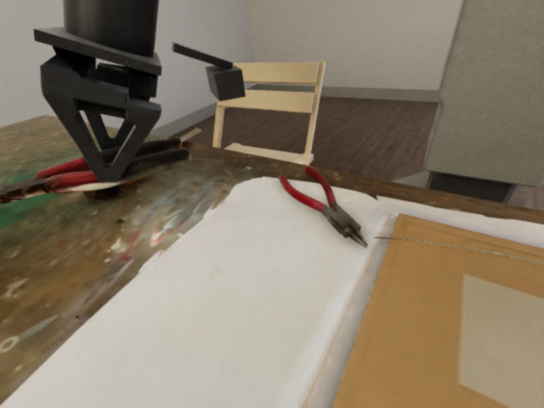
Tell me if the red handled needle nose pliers at pixel (352, 226) is nearer to the camera than 10 cm. No.
Work out whether the spot at pixel (438, 247) or the folding chair at pixel (304, 99) is the more distant one. The folding chair at pixel (304, 99).
Which is the far one, the spot at pixel (513, 226) or the spot at pixel (144, 391)? The spot at pixel (513, 226).
Is it the case that the spot at pixel (311, 138) is closer to the camera than the spot at pixel (87, 91)? No.
How far do you reckon the folding chair at pixel (304, 99) is from the red handled needle nose pliers at pixel (352, 226) in cm? 82.1 cm.
How far into the scene is the spot at pixel (38, 222), counting from the camera in cm? 27.9 cm.
Distance of the spot at pixel (173, 205) from the lens in cm? 28.4 cm.
